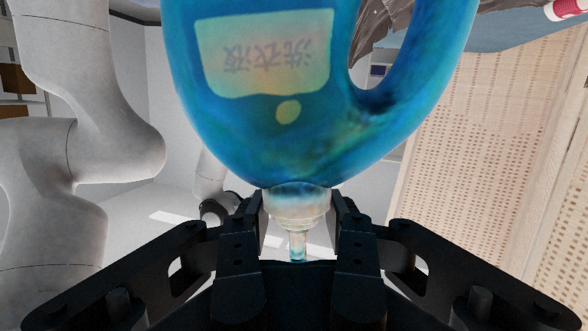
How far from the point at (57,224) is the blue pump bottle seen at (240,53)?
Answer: 15.5 inches
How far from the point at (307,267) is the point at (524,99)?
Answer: 53.2 inches
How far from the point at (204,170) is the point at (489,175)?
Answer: 46.8 inches
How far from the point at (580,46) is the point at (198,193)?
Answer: 58.3 inches
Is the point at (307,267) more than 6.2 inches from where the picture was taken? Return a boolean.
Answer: false
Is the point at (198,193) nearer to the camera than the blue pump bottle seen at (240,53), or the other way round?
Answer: That's the blue pump bottle seen at (240,53).
